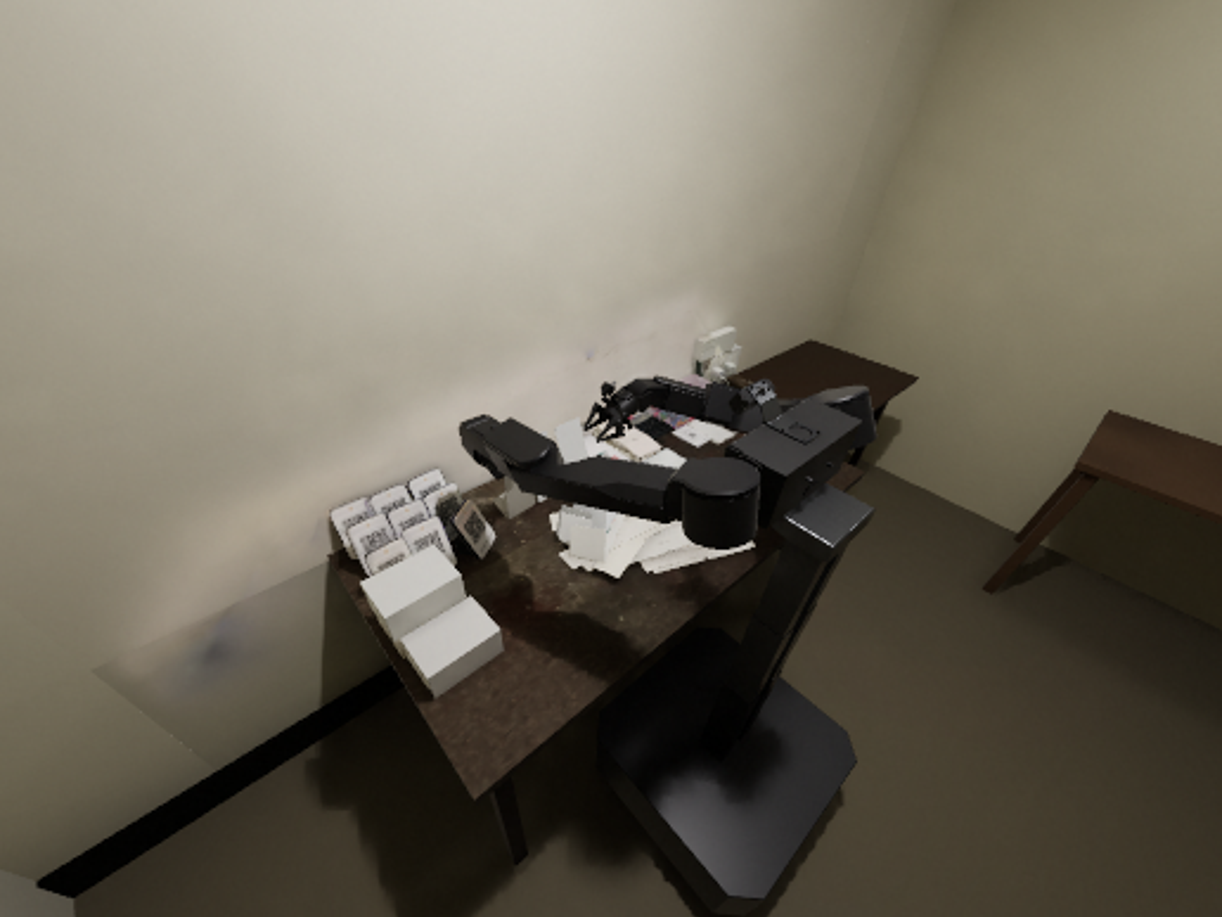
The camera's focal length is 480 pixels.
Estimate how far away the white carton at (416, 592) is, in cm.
107.6
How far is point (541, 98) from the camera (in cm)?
107.8
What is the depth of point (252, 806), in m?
1.484
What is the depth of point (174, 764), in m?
1.319
